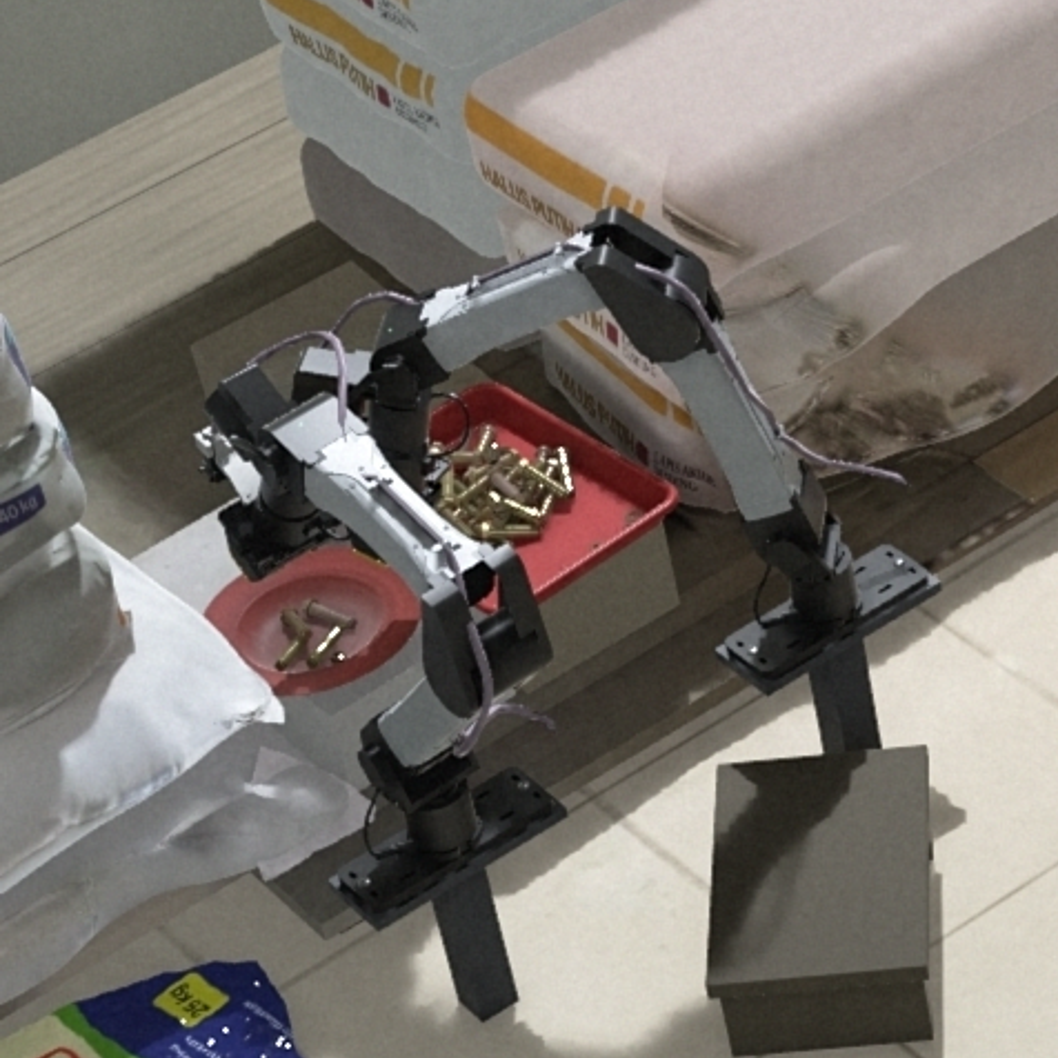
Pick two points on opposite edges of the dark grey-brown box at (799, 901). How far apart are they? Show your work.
True size: about 20.2 cm
Edges: (709, 901), (928, 901)
Size in pixels = 928 - 709 = 219 px
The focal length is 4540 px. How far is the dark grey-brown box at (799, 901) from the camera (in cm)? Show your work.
Depth = focal length * true size / size in pixels = 4540 * 20.2 / 219 = 418.8 cm
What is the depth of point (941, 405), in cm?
460.3
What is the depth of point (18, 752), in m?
4.113
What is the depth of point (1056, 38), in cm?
455.0
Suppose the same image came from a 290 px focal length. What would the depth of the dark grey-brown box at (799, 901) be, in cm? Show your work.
Depth = focal length * true size / size in pixels = 290 * 20.2 / 219 = 26.7 cm
